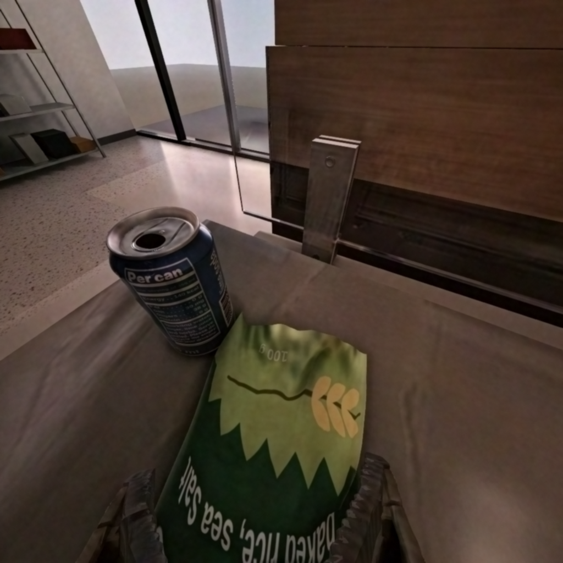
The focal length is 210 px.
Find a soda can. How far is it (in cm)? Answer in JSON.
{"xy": [183, 267], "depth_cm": 12.9}
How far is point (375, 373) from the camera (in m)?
0.193
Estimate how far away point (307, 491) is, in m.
0.102
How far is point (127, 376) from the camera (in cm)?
19.0
